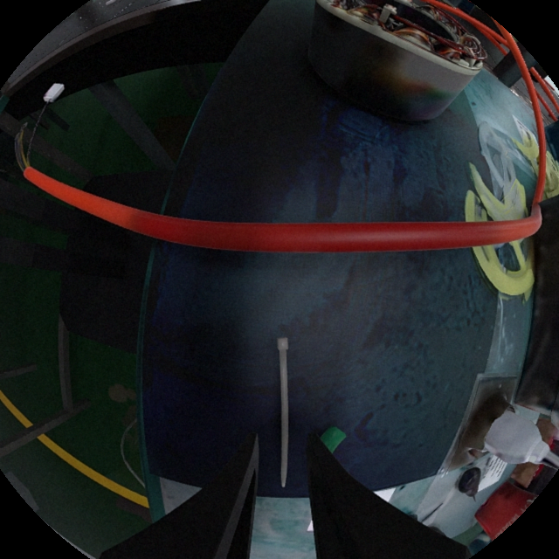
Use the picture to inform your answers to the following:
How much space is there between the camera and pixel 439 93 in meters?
0.08

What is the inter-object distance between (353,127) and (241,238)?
11.2 cm

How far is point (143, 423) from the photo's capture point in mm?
108

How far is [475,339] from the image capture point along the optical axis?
114mm

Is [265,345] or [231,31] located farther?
[231,31]

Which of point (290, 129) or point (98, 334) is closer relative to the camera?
point (290, 129)

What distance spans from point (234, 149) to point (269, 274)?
76 millimetres

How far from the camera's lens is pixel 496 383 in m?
0.11

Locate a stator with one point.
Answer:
[414, 61]

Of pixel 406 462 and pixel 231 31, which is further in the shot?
pixel 231 31

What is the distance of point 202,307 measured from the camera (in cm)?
11.3

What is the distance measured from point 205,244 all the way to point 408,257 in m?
0.10

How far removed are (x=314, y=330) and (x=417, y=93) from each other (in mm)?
151

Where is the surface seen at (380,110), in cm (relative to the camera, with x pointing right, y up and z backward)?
(6.7, 11.2, -11.6)

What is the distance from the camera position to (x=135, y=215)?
0.09 m

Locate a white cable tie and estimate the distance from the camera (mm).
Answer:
[283, 382], 109 mm

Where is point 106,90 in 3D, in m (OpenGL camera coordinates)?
(-0.406, 0.443, -0.304)

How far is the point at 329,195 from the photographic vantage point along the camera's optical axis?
11.8 centimetres

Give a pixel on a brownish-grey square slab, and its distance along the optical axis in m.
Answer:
(496, 392), 0.109 m

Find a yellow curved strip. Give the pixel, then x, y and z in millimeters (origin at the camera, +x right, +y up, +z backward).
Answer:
(500, 279), at (155, 0, -111)

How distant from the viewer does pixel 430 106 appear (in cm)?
9.8
